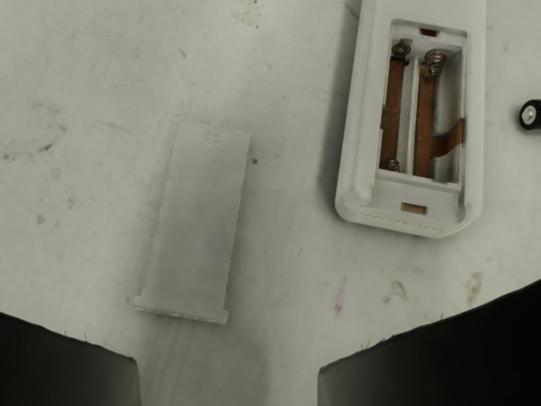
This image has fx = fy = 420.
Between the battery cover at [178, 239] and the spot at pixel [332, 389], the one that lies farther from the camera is the battery cover at [178, 239].
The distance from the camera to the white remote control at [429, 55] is 13.8 cm.
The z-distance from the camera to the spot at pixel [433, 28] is 13.5 cm.
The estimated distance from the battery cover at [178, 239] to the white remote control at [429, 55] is 9.7 cm.
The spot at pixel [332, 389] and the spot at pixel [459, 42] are 11.4 cm apart.
